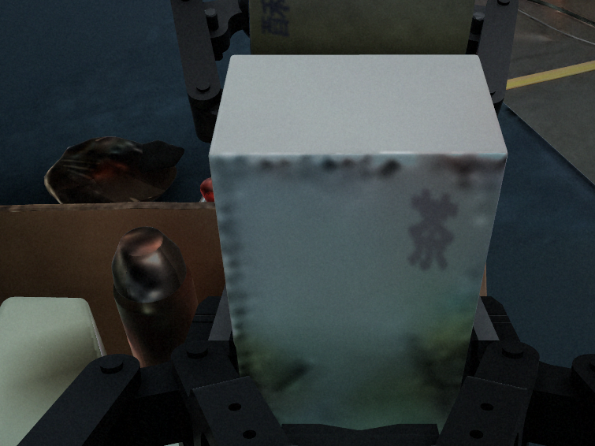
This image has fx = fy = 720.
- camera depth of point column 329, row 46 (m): 0.18
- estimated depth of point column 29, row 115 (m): 0.65
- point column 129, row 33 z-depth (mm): 754
